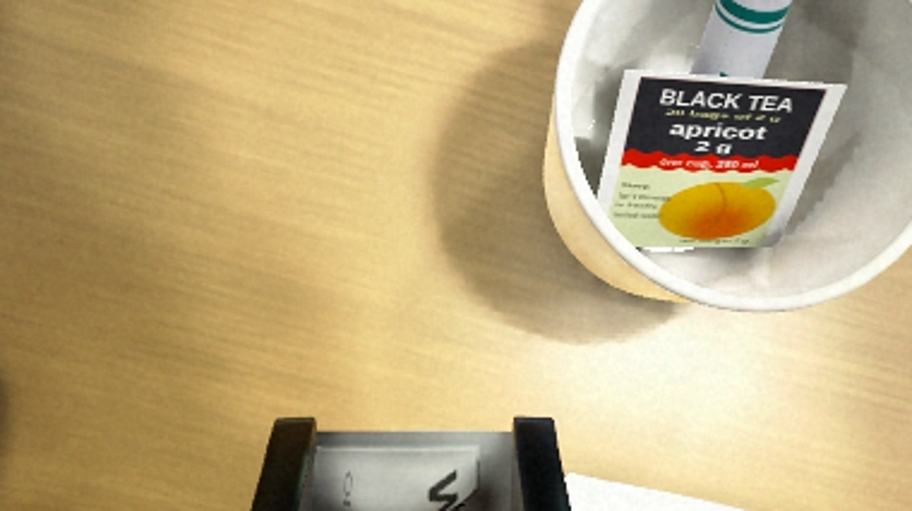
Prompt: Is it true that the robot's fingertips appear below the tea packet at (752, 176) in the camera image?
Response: yes

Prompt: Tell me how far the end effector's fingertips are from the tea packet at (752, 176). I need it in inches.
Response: 5.8 in

